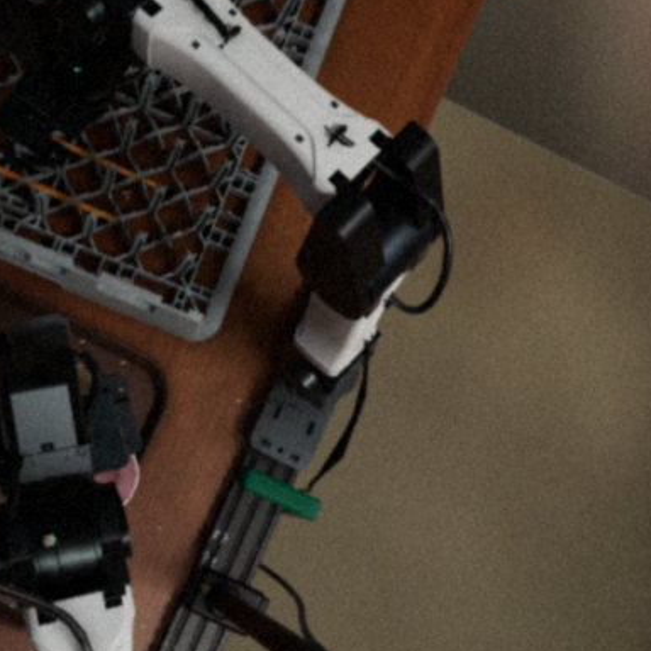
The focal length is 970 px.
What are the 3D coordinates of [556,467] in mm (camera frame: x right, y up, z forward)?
(452, -277, 1992)

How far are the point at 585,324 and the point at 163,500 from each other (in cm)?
126.6

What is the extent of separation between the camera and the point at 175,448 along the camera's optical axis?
1026 mm

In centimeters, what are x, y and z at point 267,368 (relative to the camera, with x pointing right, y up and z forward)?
(-6.5, -4.7, 106.7)

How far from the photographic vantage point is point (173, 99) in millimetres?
1063

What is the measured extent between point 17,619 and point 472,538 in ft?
3.737

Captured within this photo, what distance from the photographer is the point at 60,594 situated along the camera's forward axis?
58.5 centimetres

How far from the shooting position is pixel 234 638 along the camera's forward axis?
5.781 ft

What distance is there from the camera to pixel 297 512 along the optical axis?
1.023 meters

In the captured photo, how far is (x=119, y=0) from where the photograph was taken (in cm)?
61.0

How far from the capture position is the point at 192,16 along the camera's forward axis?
2.024 feet

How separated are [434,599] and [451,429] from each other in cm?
31.9

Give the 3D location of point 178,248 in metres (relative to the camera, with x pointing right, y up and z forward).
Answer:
(-0.162, 0.085, 1.056)

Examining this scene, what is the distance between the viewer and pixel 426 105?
3.829ft

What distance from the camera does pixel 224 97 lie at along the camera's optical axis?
628mm
